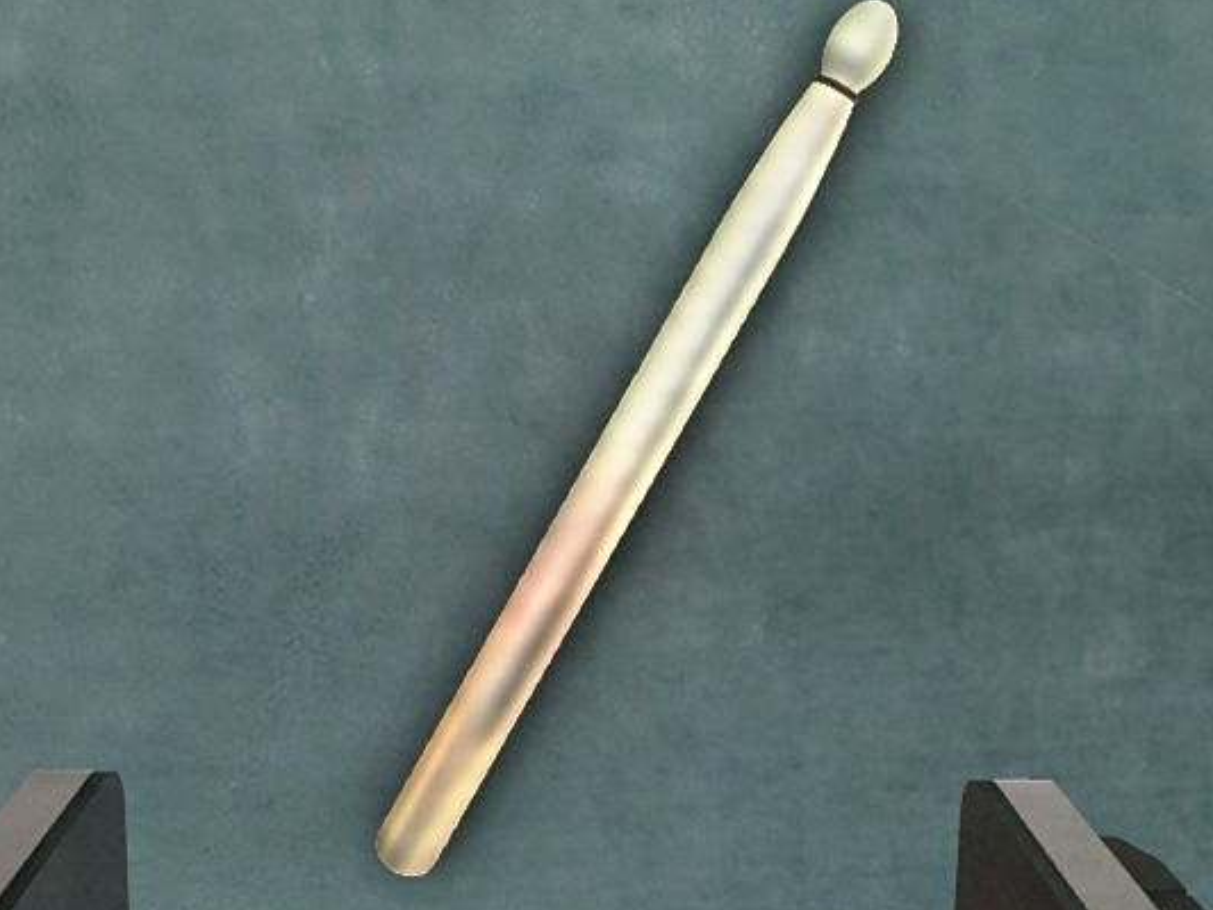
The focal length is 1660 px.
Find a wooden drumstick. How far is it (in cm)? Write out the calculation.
Pixel: (451, 751)
Edge pixels: (392, 870), (885, 2)
Span in the image = √((885 − 392)² + (870 − 2)²) = 998 px
Physical span ≈ 23.9 cm
Depth = focal length × physical span / span in the image = 1660 × 23.9 / 998 = 39.8 cm
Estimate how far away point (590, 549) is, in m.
0.401
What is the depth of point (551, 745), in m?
0.425
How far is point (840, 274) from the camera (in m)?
0.405
